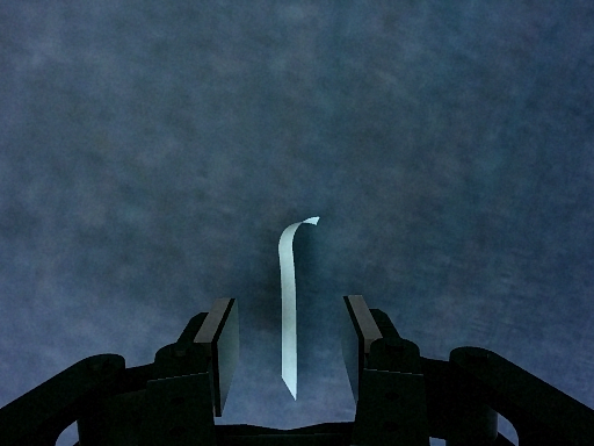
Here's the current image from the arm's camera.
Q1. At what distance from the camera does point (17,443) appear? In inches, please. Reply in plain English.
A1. 3.1 inches, roughly.

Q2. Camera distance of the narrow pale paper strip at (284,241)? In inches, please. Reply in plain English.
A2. 6.6 inches, roughly.

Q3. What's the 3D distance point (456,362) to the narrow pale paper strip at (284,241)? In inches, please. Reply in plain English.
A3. ~3.2 inches

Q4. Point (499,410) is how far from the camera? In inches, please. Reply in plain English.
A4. 3.6 inches or so.

